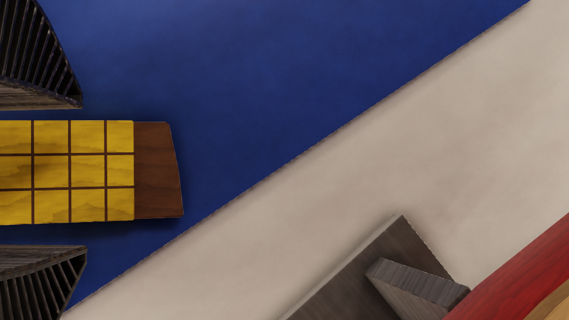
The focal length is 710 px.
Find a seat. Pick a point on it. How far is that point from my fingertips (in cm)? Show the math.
Where the fingertips would meet: at (39, 176), depth ≈ 19.2 cm
Seat: at (112, 186), depth ≈ 21.1 cm
Ahead = object depth - fingertip depth = 21.1 - 19.2 = 1.9 cm
Right of the fingertips ≈ 1.4 cm
Down from the fingertips ≈ 0.4 cm
Straight-line distance = √(ahead² + right² + down²) = √(1.9² + 1.4² + 0.4²) = 2.4 cm
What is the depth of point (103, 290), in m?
0.222
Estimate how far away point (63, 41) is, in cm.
21.8
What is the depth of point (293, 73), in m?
0.239
